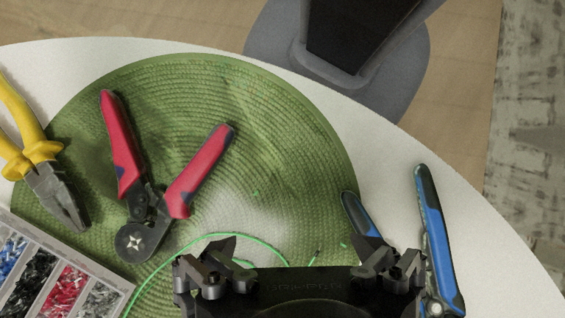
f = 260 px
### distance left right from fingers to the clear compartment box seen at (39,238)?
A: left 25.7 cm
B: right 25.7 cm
A

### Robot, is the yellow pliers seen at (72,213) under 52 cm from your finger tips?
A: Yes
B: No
A

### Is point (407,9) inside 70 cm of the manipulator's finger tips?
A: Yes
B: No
A

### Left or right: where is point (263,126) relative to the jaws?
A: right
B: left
B

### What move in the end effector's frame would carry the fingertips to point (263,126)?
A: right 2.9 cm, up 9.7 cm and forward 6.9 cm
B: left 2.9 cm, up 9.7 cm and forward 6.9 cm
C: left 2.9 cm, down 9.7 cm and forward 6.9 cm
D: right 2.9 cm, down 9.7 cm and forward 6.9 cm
B

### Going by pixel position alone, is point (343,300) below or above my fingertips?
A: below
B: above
A

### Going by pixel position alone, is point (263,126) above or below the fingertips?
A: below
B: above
B

